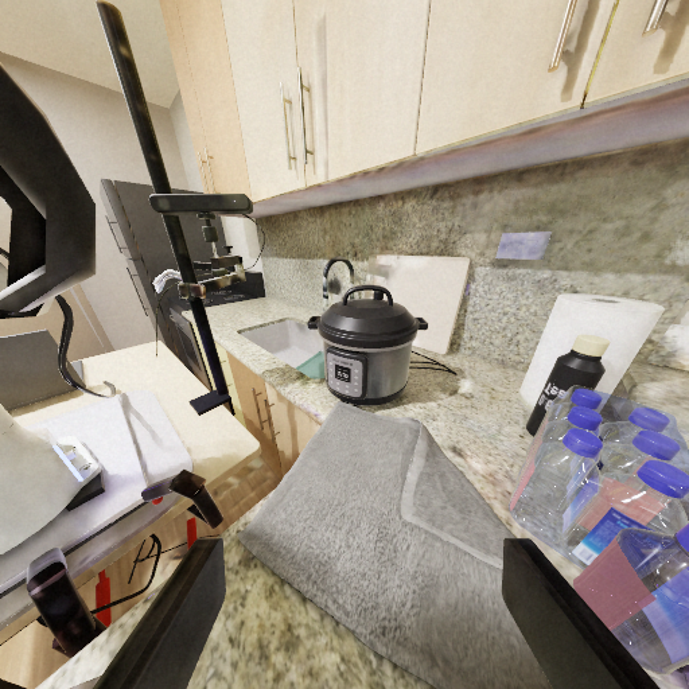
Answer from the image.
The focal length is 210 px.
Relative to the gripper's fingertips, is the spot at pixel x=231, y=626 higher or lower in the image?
Lower
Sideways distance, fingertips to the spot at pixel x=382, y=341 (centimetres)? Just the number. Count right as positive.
7.9
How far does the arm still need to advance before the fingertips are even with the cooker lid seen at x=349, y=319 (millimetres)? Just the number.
427
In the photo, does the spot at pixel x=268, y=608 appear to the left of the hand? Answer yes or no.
Yes
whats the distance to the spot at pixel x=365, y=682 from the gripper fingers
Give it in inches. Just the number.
11.9
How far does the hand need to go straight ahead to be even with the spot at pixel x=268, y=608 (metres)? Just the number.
0.157
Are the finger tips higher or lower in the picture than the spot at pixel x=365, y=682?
Higher
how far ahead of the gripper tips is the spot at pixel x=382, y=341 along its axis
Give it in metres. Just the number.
0.398
